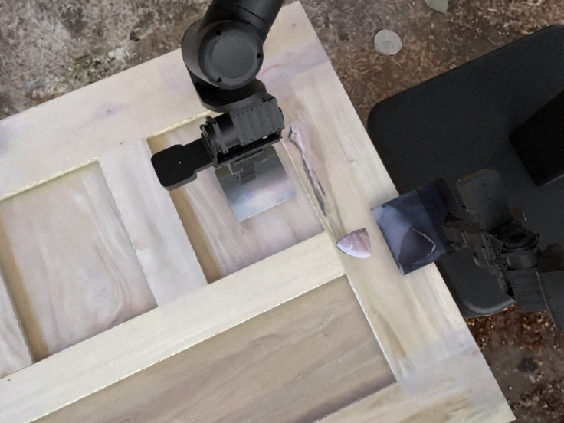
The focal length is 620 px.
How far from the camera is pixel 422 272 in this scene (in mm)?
1016

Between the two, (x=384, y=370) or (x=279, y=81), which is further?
(x=279, y=81)

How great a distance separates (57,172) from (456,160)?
0.922 m

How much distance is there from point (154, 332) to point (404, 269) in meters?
0.416

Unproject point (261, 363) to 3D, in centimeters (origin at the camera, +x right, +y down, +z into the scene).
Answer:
(-3.3, 24.4, 98.9)

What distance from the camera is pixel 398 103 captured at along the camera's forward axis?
4.981 feet

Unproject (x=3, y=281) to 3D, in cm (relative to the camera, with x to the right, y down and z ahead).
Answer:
(-44.8, 11.3, 99.0)

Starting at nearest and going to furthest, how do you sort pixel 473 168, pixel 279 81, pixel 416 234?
pixel 416 234 → pixel 279 81 → pixel 473 168

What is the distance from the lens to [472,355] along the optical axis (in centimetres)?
99.0

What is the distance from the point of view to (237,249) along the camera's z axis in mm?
1027

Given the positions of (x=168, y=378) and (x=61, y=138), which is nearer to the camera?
(x=168, y=378)

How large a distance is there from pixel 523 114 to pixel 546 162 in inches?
7.07

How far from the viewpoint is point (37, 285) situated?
100.2cm

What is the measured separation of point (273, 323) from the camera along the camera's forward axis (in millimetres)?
1003

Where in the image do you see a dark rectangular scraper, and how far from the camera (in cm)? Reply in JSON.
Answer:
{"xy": [424, 246], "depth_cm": 101.0}

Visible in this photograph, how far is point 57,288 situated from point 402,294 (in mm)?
563

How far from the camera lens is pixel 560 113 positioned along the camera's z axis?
1.272 metres

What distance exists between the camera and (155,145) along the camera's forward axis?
1.060 m

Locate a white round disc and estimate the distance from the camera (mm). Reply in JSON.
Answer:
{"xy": [382, 39], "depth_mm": 1894}
